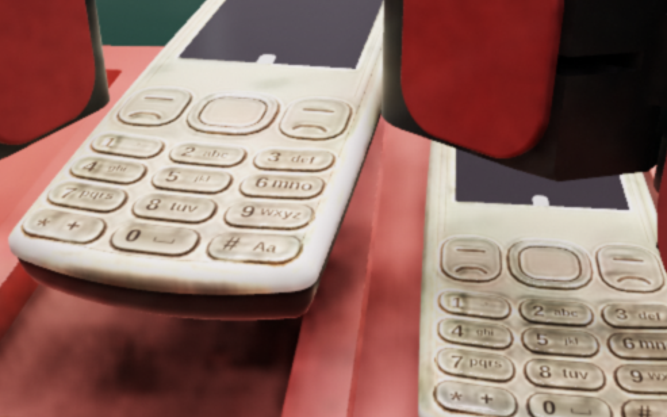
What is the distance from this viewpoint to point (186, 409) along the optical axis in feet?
0.494

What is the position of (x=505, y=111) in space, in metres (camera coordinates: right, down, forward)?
(0.027, -0.015, 0.118)

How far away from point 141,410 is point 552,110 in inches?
3.88

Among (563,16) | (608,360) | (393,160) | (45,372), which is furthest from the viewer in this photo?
(393,160)

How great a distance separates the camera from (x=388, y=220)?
19.9 cm

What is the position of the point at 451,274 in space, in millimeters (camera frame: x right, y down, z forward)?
(25, 14, 159)

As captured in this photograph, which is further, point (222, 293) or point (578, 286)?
point (578, 286)

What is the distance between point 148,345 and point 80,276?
0.052m

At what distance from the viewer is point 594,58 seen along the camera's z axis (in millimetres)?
118

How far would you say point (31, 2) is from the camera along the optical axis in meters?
0.127

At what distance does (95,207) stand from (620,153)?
8.6 cm

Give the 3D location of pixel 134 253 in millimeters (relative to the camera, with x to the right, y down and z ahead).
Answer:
(-31, 7, 115)

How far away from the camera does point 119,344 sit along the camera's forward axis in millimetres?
166

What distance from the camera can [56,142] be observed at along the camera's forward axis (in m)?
0.240

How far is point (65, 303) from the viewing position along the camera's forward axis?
6.99 inches

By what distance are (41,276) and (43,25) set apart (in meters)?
0.044

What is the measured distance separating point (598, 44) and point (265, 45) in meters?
0.084

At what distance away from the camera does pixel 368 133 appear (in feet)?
0.473

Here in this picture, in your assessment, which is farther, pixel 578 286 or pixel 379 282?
pixel 379 282

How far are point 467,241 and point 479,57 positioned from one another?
0.193 ft

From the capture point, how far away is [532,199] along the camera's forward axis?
0.181 m

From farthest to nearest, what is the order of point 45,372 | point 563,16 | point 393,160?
1. point 393,160
2. point 45,372
3. point 563,16
